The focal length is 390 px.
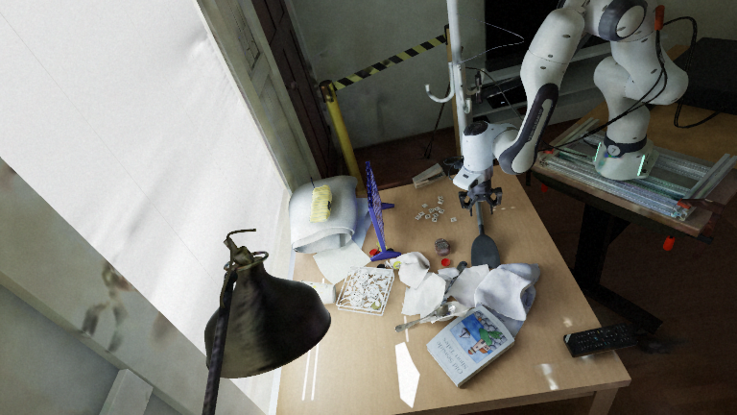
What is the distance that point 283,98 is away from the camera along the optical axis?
1877 millimetres

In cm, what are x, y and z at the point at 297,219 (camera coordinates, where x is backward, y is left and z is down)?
(-150.3, 27.9, 4.7)

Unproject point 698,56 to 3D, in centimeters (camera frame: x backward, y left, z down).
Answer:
(-169.7, -144.9, -66.5)

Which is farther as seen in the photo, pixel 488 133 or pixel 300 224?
pixel 300 224

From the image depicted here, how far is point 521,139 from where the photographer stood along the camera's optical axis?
1.040 meters

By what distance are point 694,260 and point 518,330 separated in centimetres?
143.5

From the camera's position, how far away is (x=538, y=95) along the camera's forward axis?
3.238 ft

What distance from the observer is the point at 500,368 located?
39.30 inches

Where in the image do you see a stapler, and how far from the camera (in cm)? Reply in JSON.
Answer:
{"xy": [436, 173], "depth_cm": 158.7}

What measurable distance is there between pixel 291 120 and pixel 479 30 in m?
1.653

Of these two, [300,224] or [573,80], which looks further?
[573,80]

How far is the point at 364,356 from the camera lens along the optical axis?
1.110 meters

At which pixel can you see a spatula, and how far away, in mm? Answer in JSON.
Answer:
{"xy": [481, 250], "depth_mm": 1263}

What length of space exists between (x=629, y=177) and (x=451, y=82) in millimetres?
759

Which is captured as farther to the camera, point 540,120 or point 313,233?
point 313,233

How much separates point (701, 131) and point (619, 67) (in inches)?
24.83

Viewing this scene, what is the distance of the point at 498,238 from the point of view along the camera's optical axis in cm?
131.1

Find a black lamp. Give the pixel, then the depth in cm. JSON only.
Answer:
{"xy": [271, 309], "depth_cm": 57.3}

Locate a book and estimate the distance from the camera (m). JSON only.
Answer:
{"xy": [476, 345], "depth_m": 1.034}

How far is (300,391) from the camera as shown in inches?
42.45

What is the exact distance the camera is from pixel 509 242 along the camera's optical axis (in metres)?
1.289
